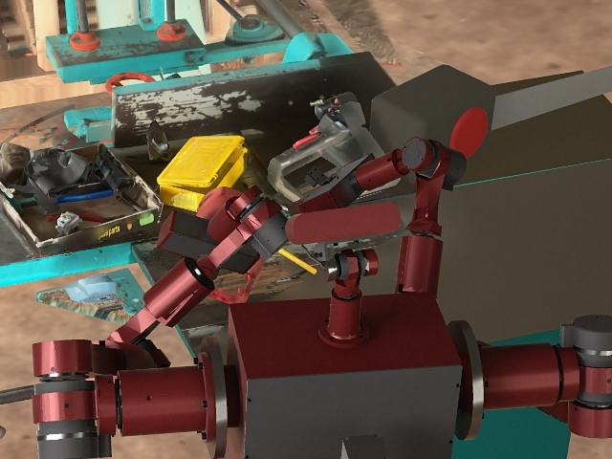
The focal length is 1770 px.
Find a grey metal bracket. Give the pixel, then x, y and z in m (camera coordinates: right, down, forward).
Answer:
(158, 151), at (-0.295, -0.156, 3.541)

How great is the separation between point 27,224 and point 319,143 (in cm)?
57.8

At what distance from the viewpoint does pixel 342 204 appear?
3.01 meters

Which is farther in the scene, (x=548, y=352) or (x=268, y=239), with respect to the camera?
(x=268, y=239)

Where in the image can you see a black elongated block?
[122, 185]

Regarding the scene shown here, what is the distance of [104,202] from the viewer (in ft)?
11.18

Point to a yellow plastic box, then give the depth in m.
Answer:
(200, 164), 3.430 m

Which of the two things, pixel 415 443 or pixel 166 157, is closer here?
pixel 415 443

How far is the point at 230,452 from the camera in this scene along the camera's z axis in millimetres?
2627

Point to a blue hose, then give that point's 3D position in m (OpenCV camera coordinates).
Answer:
(79, 198), at (-0.433, -0.059, 3.395)

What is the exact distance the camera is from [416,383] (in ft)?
8.10

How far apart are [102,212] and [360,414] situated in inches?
41.27

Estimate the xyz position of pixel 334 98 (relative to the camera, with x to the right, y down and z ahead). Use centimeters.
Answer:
(5.7, -26.3, 357.1)

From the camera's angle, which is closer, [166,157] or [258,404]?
[258,404]

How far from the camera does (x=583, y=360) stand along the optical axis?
2602 mm

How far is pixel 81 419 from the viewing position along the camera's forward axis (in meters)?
2.47

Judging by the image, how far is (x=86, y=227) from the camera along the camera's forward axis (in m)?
3.33

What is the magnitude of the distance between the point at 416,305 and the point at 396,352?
0.12 meters

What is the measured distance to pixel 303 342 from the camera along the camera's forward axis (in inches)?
98.07

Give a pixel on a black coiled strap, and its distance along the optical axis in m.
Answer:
(49,185), 3.347 m

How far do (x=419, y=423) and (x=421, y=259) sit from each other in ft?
1.53

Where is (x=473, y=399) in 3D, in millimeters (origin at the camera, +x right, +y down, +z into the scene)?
(238, 241, 2515)
